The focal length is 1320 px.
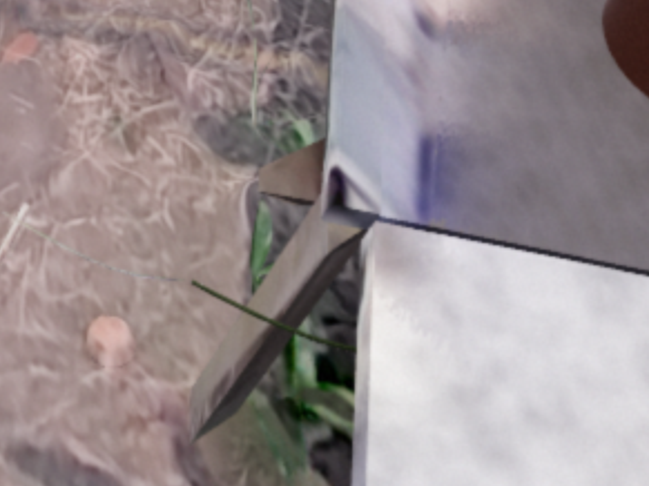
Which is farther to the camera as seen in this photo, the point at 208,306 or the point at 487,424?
the point at 208,306

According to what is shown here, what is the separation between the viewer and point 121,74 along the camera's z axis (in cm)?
136.9

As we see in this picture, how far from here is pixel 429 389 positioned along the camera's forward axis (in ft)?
2.72

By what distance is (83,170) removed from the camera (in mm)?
1298

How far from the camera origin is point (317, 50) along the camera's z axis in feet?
4.77

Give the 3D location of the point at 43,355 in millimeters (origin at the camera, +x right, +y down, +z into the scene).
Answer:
(-258, 103, 1214)

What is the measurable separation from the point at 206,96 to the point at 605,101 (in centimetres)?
51.2

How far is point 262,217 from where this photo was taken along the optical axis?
127.1cm

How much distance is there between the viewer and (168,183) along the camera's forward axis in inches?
52.40

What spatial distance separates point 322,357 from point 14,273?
0.30 metres

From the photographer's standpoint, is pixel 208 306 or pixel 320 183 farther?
pixel 208 306

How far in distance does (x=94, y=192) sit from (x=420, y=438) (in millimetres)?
594

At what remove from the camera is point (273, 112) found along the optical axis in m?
1.40

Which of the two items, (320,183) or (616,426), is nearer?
(616,426)

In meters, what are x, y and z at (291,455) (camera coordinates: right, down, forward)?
(-0.031, 0.200, 1.244)

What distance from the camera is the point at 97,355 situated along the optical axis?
1222mm

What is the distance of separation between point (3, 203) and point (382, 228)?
1.713 feet
